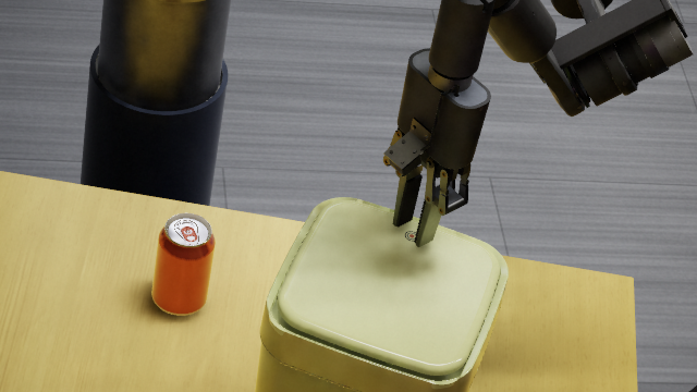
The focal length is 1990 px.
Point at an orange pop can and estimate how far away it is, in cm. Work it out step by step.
Location: (187, 278)
Edge pixels: (175, 314), (191, 213)
Apparent span = √((191 - 175)² + (314 - 213)²) = 102 px
True span ≈ 12.0 cm
Depth = focal length × true span / apparent span = 1990 × 12.0 / 102 = 234.1 cm
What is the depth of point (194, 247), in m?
2.23
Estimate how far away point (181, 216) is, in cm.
226.2
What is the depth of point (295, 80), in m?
3.83
